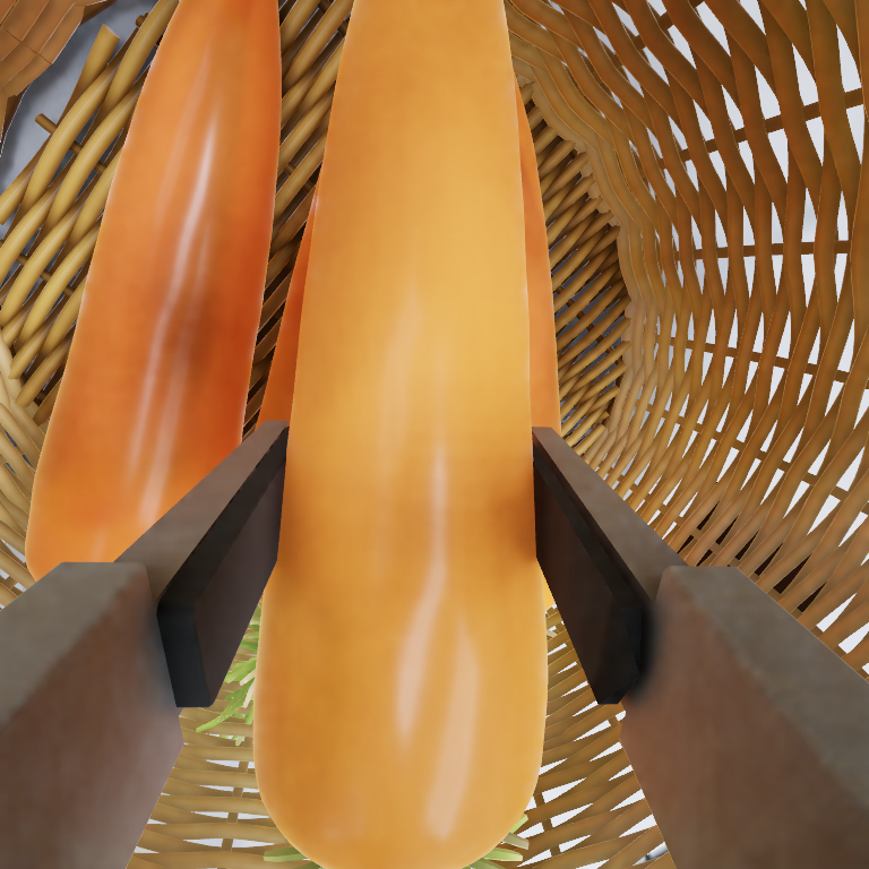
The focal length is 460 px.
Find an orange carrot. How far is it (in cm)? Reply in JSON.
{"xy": [427, 162], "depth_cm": 5.7}
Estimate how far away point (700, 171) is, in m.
0.103
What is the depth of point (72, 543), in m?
0.100
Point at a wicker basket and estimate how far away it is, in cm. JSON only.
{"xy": [781, 561], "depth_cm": 12.1}
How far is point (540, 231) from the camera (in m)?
0.106
